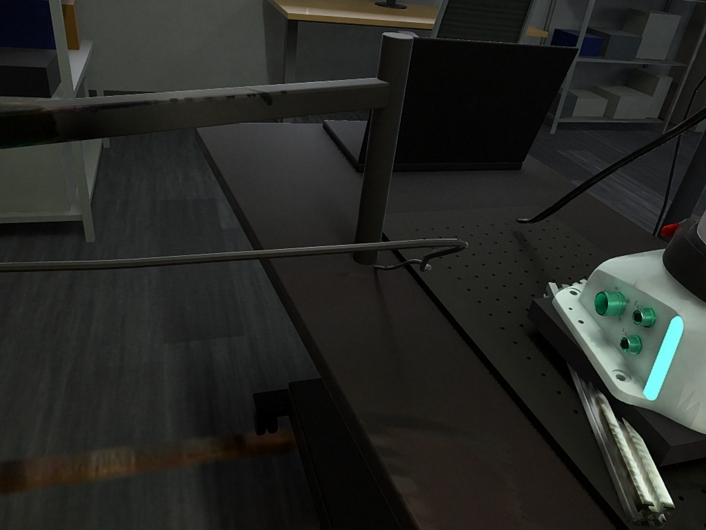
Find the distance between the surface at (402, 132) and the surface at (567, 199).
36.6 cm

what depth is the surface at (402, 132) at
96.3 cm

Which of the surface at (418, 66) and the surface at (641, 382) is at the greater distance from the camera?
the surface at (418, 66)

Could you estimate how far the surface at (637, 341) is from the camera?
49.6 cm

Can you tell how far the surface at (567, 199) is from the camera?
67.6 cm

